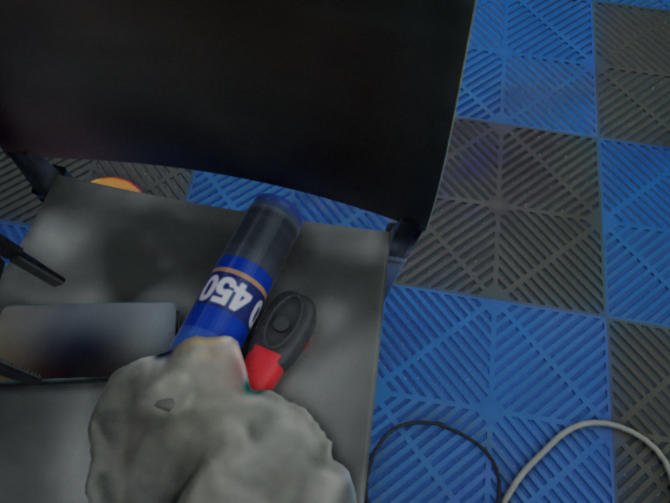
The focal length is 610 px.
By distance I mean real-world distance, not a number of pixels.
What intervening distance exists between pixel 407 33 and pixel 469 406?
2.375 ft

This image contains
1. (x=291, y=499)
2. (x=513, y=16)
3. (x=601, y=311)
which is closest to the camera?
(x=291, y=499)

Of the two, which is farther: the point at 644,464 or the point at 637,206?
the point at 637,206

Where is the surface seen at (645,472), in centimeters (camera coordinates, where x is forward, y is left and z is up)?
(99.5, -49.6, -35.4)

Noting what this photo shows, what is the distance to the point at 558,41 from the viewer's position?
1401 mm

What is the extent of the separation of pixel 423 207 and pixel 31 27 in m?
0.39

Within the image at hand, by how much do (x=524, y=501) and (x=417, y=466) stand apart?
0.563 feet

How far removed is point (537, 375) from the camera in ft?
3.46

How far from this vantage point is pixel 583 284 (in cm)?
113.5

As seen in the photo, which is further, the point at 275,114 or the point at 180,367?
the point at 275,114

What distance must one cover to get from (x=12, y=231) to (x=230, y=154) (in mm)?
703

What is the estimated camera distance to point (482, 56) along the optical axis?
136.5 cm

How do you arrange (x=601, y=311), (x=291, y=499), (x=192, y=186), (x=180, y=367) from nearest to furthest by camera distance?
(x=291, y=499) → (x=180, y=367) → (x=601, y=311) → (x=192, y=186)

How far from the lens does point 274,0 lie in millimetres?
481

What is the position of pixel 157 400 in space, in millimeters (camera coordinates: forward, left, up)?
(520, 152, -128)

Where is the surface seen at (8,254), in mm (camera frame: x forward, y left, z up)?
(535, 291, -2)

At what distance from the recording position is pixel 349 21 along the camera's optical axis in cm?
47.5

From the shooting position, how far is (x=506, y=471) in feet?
3.24

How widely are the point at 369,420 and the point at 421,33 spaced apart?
33.5 cm

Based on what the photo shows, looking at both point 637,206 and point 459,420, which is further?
point 637,206

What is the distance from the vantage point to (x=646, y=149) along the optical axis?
1280 mm

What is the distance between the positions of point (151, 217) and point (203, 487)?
323 mm

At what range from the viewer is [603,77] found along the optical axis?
135.5cm
